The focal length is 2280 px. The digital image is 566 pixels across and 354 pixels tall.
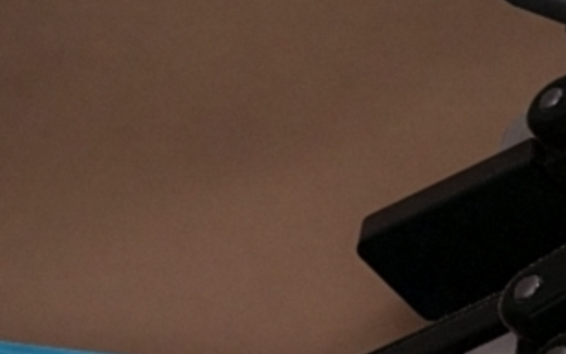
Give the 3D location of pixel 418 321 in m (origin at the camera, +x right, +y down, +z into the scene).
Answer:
(0.025, 0.027, 0.421)

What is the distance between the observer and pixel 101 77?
47.3cm

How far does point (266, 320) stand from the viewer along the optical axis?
0.421 metres

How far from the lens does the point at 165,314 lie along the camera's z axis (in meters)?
0.422

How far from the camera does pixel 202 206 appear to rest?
1.457 ft

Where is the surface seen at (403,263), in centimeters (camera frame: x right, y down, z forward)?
(2.0, 1.5, 38.4)

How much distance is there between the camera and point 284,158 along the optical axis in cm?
45.5

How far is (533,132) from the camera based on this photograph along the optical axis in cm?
36.5

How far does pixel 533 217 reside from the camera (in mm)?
372

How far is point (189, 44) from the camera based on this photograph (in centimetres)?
48.1

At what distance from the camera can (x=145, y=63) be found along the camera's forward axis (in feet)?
1.563
